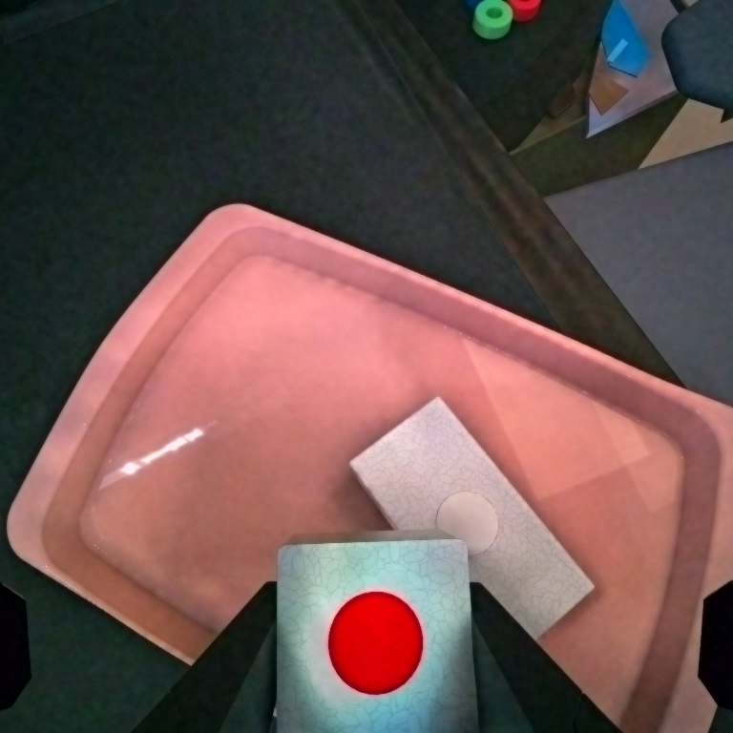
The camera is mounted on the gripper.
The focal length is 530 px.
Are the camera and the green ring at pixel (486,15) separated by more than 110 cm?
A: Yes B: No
B
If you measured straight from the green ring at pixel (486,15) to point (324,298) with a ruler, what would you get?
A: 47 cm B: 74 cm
A
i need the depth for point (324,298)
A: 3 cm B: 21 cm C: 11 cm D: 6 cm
B
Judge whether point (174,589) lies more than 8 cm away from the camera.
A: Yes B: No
A
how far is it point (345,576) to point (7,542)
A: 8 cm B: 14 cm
B
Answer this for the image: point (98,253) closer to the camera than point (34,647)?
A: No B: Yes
A
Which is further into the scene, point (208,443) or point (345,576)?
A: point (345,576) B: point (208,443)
B
